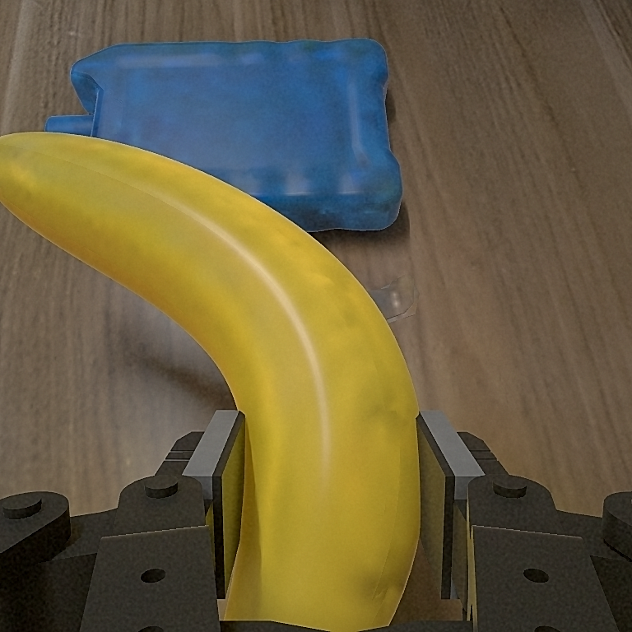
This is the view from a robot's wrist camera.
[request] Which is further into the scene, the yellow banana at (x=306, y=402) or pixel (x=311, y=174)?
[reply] pixel (x=311, y=174)
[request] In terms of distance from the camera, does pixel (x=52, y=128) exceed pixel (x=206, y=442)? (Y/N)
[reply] Y
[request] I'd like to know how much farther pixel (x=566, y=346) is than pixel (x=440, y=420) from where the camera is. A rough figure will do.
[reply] approx. 10 centimetres
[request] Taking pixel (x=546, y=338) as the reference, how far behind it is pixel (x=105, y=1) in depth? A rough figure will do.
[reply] approx. 8 centimetres
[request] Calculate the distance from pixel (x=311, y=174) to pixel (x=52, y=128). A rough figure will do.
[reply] approx. 11 centimetres
